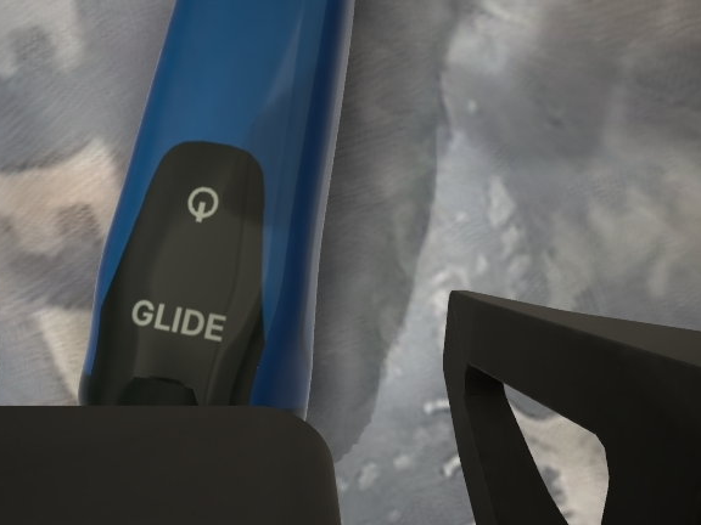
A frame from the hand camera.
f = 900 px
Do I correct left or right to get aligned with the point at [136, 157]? left
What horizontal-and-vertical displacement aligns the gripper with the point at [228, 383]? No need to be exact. right 0 in, then down 1 in
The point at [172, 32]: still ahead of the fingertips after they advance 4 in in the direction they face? no
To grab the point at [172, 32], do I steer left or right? left
